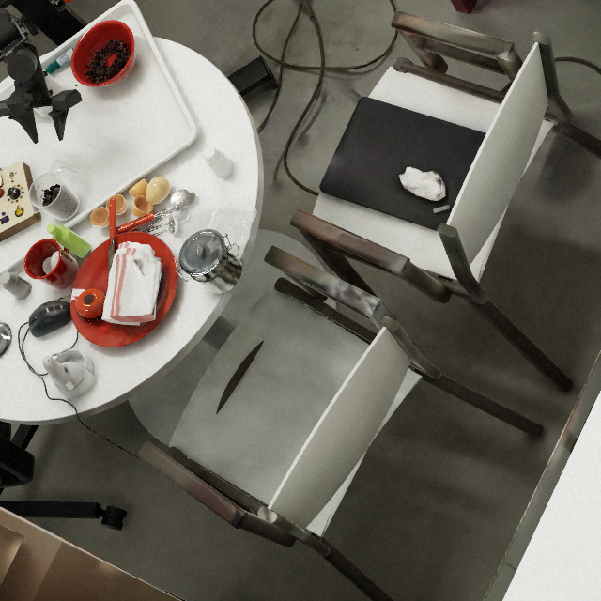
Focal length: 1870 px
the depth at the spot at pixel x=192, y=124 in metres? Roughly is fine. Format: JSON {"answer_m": 3.9}
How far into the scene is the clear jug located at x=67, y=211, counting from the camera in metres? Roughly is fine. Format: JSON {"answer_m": 4.0}
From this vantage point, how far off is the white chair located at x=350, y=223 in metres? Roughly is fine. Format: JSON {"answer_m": 4.1}
